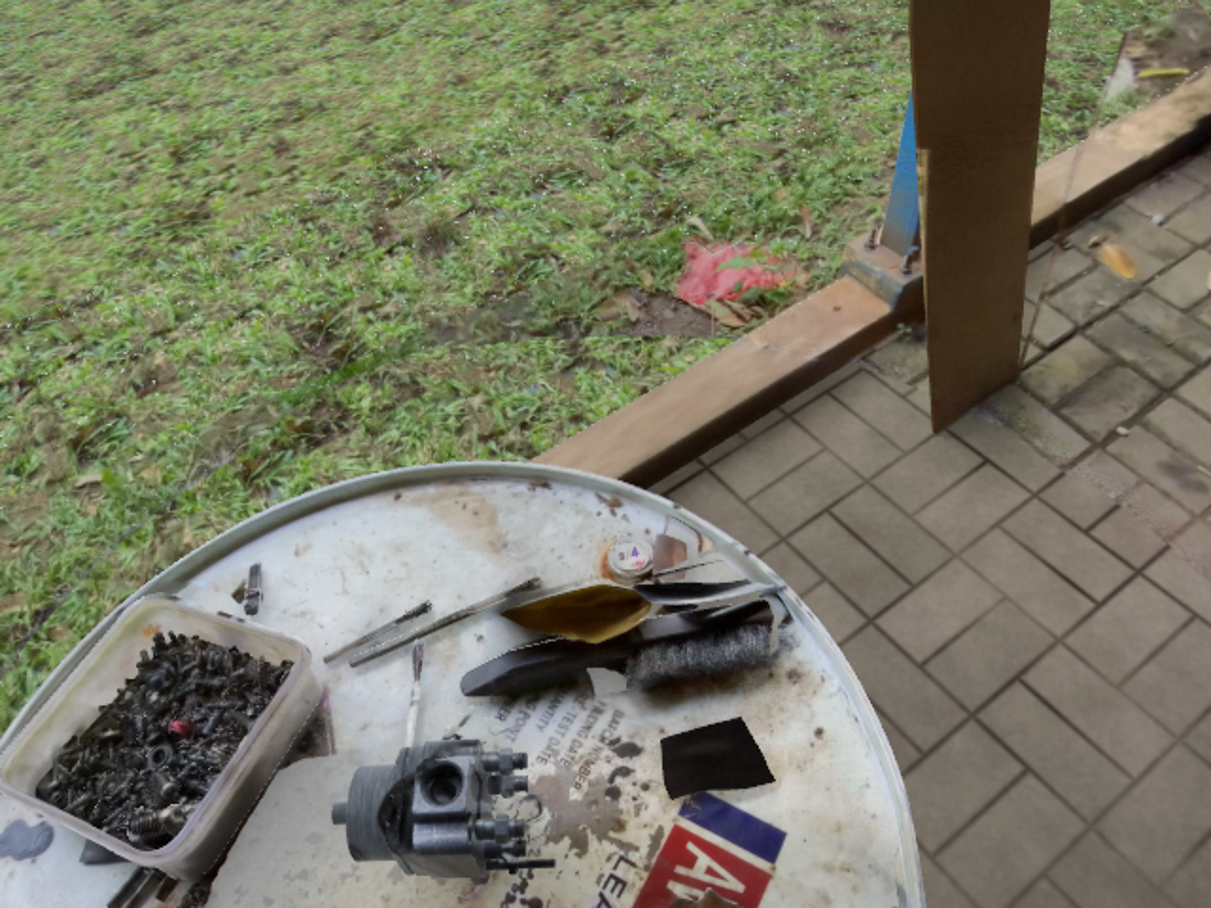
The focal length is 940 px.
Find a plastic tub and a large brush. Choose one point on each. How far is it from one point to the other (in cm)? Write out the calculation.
Plastic tub: at (188, 861), depth ≈ 55.0 cm
Large brush: at (687, 642), depth ≈ 63.4 cm
Offset in the image plane ≈ 31.8 cm
Depth offset = 63.4 - 55.0 = 8.4 cm
Total distance = √(offset in the image plane² + depth offset²) = √(31.8² + 8.4²) = 32.9 cm
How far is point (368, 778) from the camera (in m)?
0.527
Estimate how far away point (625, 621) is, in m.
0.644
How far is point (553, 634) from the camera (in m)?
0.640
